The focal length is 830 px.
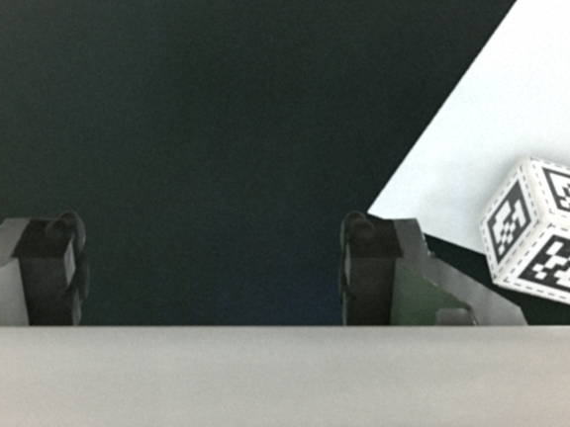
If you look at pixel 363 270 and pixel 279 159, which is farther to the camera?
pixel 279 159

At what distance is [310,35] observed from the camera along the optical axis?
0.756 ft

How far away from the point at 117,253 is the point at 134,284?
0.016 m

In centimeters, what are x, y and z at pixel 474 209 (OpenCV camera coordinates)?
(6.2, -0.1, 27.3)

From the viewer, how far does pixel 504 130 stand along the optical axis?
252mm

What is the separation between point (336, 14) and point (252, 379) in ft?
0.472

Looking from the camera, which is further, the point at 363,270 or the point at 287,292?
the point at 287,292

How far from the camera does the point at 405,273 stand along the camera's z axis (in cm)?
14.6

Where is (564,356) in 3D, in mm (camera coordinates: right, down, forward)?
(37, 19, 110)

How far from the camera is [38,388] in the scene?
0.103 m

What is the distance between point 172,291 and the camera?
0.301m

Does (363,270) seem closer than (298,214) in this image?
Yes

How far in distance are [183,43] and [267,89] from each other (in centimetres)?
2.8

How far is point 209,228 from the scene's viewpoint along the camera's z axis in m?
0.280

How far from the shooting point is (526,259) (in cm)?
24.5

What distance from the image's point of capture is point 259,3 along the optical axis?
22.4 centimetres

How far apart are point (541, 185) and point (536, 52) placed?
0.128ft
